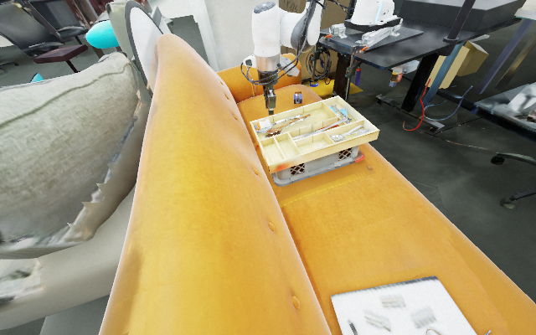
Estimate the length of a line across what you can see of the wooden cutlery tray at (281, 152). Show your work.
Real size ~ 45.3 cm
Edge pixels: (262, 155), (368, 120)
Size in pixels = sqrt((368 - 262)**2 + (155 - 120)**2) = 112 px
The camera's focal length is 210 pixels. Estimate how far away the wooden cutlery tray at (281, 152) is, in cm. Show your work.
Distance = focal length * real size / size in pixels = 210 * 45.3 / 112 = 84.9 cm
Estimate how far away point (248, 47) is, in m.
1.429
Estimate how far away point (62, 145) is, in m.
0.447
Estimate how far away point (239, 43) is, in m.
1.396
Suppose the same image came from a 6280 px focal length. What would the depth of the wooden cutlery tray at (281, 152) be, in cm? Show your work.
Distance = focal length * real size / size in pixels = 6280 * 45.3 / 112 = 2540.0 cm
